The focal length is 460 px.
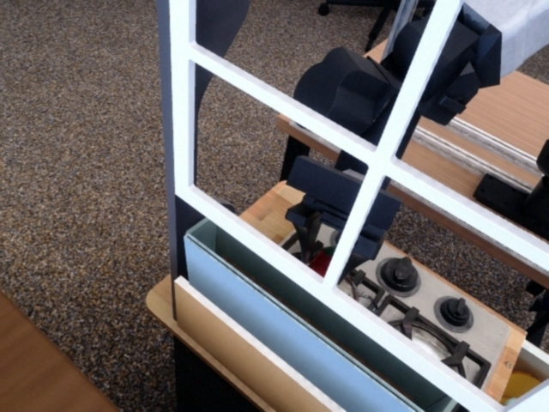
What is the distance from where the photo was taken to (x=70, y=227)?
1.221 m

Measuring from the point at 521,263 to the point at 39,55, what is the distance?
5.769 feet

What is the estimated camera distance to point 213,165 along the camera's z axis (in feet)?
4.781

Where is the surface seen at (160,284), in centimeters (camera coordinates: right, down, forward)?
(-13.7, 9.4, 54.8)

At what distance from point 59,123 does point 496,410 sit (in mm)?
1529

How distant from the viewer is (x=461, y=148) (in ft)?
2.682

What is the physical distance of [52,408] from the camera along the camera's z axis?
1.011ft

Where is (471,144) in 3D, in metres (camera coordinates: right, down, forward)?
(0.358, -0.112, 0.829)

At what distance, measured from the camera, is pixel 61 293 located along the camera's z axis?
109.3 cm

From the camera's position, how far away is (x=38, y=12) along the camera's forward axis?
1918mm

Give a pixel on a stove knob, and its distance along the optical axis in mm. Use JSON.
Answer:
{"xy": [395, 277], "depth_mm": 566}

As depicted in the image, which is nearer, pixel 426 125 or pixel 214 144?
pixel 426 125

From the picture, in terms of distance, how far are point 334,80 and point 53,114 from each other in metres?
1.401

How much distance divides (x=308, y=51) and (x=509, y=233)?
1.959 metres

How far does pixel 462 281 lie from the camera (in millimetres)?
1287

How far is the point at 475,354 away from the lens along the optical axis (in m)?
0.521

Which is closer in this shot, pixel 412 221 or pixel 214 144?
pixel 412 221
